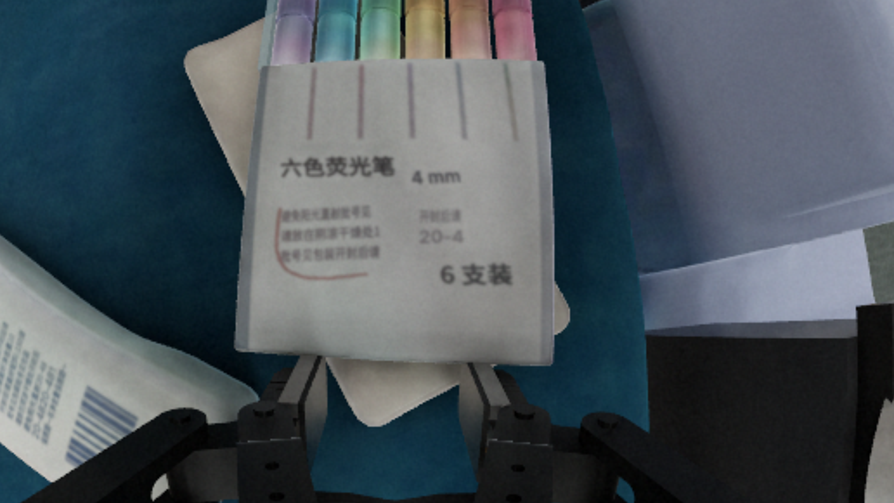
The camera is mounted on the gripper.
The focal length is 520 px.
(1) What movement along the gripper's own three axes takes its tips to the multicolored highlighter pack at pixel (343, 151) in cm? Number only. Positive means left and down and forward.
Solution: [1.6, -6.9, 1.8]
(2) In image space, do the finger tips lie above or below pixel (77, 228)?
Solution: below
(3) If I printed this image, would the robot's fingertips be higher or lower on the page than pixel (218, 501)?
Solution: higher
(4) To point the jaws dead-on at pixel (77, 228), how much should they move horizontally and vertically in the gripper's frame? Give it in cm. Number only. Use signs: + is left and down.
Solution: [13.4, -4.3]
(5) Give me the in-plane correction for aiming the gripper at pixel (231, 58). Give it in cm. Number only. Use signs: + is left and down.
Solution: [6.1, -10.7]
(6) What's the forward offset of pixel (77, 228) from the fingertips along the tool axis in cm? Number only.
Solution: 5.2
